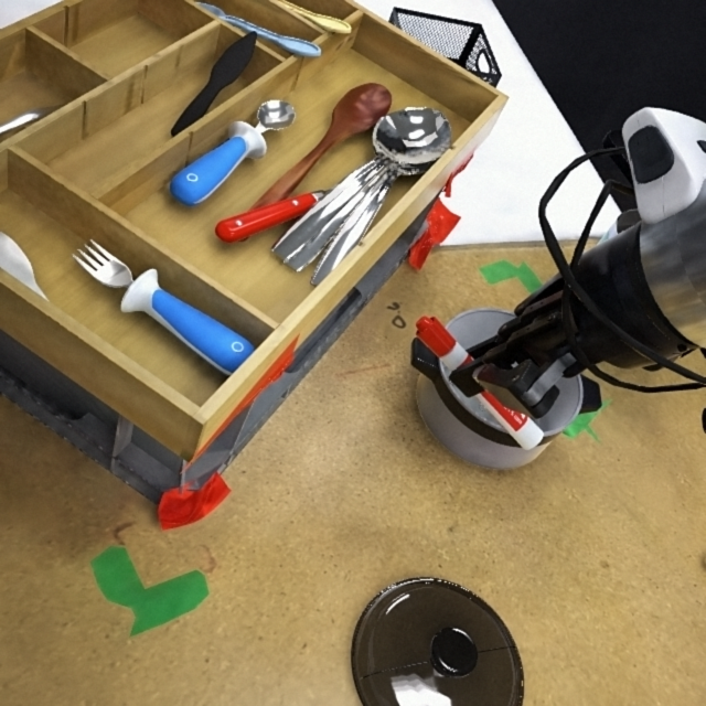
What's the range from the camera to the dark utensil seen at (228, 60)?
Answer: approximately 0.672 m
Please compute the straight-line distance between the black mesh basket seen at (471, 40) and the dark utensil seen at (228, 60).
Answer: approximately 0.445 m
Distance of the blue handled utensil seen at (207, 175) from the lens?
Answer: approximately 0.599 m
